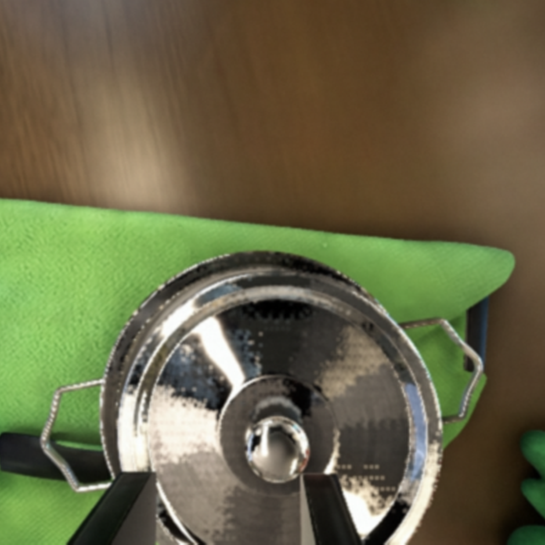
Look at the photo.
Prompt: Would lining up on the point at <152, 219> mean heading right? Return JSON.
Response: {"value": false}

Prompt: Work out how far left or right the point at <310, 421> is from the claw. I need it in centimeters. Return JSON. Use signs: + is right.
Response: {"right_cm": 2.2}

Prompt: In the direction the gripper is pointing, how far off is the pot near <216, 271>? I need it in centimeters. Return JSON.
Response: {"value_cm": 2.8}

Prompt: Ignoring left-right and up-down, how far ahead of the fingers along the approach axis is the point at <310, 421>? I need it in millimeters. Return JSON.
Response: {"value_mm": 24}

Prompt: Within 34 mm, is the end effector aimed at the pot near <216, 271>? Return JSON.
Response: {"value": false}

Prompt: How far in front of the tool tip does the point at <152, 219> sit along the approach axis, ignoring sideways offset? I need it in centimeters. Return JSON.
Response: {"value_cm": 5.8}

